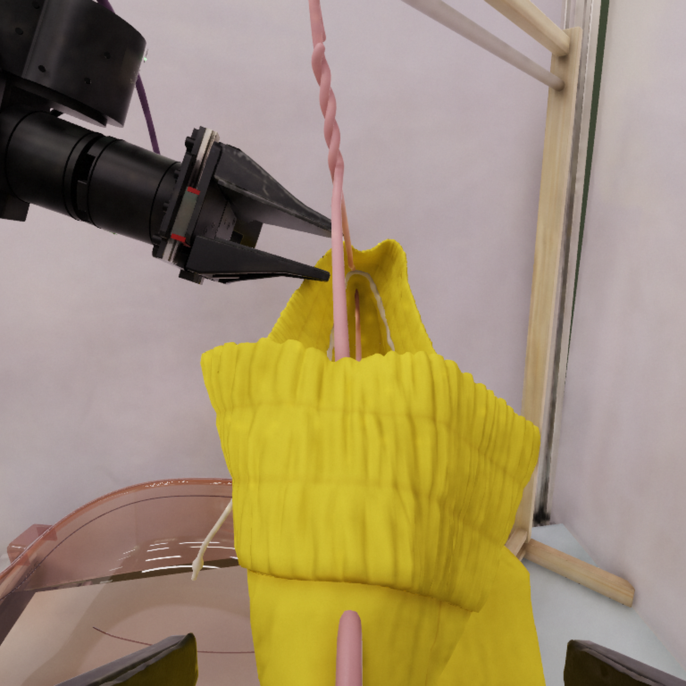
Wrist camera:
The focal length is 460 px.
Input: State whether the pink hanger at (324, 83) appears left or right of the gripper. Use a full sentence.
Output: The pink hanger at (324, 83) lies to the gripper's left.
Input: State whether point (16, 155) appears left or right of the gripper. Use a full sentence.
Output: Point (16, 155) lies to the gripper's left.
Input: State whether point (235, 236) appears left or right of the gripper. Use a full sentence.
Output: Point (235, 236) lies to the gripper's left.
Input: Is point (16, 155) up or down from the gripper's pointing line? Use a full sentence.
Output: In the gripper's frame, pointing straight at point (16, 155) requires the gripper to move up.
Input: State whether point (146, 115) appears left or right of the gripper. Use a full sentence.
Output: Point (146, 115) lies to the gripper's left.
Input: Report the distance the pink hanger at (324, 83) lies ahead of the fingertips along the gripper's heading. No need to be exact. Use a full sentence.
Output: The forward distance from the fingertips along the gripper's pointing direction to the pink hanger at (324, 83) is 13 cm.
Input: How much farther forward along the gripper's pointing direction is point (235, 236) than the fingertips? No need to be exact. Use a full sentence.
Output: The along-axis distance from the fingertips to point (235, 236) works out to 33 cm.
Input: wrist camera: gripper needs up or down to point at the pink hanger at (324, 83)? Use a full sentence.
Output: To face the pink hanger at (324, 83) head-on, the arm should shift in its camera frame up.
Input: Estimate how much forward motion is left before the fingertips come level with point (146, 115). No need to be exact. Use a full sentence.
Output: Measured along the approach axis, the fingertips are short of point (146, 115) by 33 cm.
